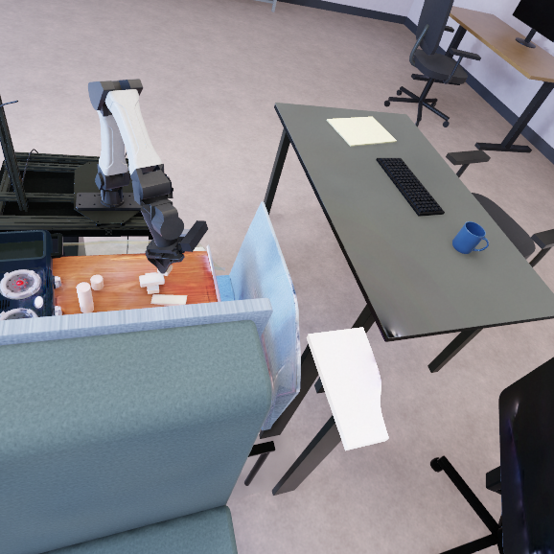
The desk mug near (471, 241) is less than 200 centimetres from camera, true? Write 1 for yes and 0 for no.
1
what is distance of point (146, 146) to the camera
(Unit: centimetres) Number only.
93.9
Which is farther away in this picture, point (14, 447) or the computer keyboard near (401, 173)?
computer keyboard near (401, 173)
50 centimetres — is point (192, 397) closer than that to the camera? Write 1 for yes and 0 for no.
0
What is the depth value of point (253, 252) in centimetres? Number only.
137.6
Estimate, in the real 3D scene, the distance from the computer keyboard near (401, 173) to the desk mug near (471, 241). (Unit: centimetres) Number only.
44.9
